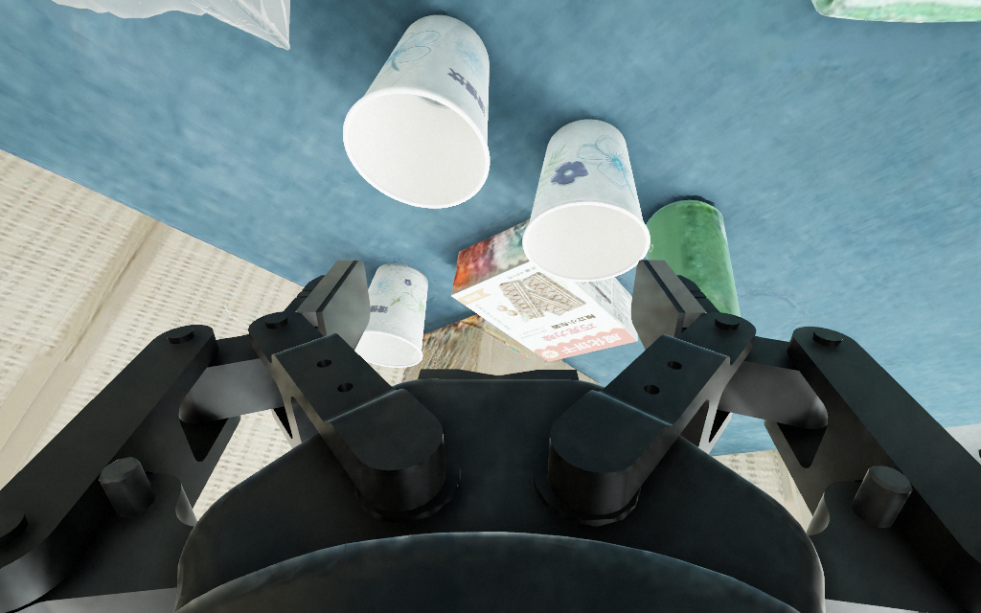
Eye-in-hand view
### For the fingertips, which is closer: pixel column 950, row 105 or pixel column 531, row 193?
pixel column 531, row 193

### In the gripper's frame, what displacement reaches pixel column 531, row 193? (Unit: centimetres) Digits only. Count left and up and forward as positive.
(-2.3, -2.6, 21.7)

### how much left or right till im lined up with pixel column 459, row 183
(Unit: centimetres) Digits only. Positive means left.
2.3

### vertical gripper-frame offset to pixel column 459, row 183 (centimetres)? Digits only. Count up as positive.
0.3

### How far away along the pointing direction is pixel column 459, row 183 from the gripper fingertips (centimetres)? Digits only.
12.3

